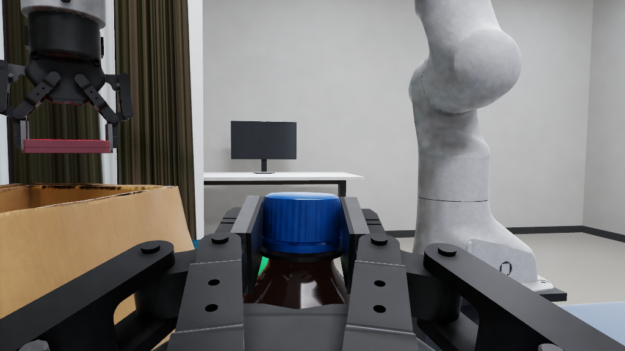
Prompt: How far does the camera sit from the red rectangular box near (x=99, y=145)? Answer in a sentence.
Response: The depth is 17.8 inches.

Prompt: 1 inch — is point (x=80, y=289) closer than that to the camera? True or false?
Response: False.

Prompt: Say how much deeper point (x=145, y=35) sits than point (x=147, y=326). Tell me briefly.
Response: By about 58.4 inches.

